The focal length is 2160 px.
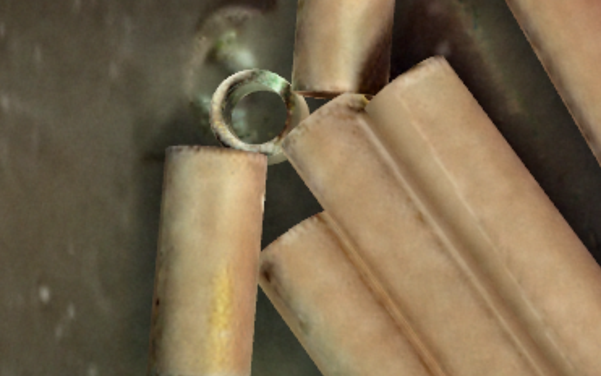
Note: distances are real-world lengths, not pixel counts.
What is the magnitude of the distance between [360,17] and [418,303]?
2.25 inches

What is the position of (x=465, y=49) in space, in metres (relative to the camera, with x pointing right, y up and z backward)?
(0.033, 0.028, -0.433)

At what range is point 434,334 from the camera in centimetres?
41.4

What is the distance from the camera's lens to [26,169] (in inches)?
15.14

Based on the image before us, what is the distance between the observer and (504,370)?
40.9cm

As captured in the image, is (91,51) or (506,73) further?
(506,73)

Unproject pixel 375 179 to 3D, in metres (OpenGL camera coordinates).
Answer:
(0.014, 0.002, -0.417)

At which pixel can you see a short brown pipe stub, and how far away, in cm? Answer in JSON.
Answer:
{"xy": [208, 263], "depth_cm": 41.3}

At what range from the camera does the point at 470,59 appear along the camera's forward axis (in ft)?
1.419

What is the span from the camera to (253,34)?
17.33 inches

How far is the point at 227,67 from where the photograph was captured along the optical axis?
0.439m

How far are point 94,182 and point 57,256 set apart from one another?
1.9cm

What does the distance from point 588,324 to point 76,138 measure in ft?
0.335

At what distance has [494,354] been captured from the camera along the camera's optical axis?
410 millimetres

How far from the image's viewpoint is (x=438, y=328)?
41.3cm

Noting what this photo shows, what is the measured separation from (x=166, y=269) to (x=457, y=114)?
64 mm

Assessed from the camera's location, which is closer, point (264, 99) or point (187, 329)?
point (187, 329)
